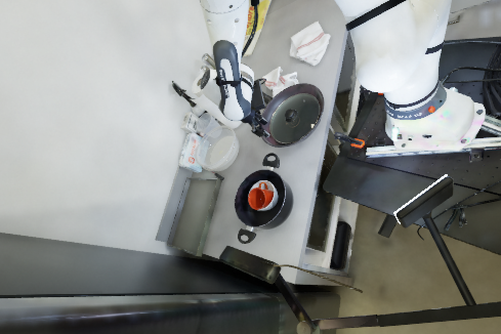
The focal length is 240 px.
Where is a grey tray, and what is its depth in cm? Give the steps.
Location: (192, 209)
Edges: (183, 251), (203, 178)
Size in the image = sqrt((203 - 183)^2 + (251 - 178)^2) = 76 px
Physical size ≈ 42.2 cm
Depth = focal length * physical size / size in the image = 240 * 42.2 / 76 = 133.3 cm
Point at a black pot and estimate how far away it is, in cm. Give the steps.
Location: (259, 218)
Edges: (246, 177), (274, 228)
Size in the image = sqrt((274 - 246)^2 + (228 - 177)^2) = 58 px
Physical size ≈ 25.7 cm
Depth = focal length * physical size / size in the image = 240 * 25.7 / 58 = 106.3 cm
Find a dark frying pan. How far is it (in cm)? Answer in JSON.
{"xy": [299, 87], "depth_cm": 107.3}
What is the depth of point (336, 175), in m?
0.849
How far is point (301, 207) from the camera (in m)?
0.943
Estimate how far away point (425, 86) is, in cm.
52.7
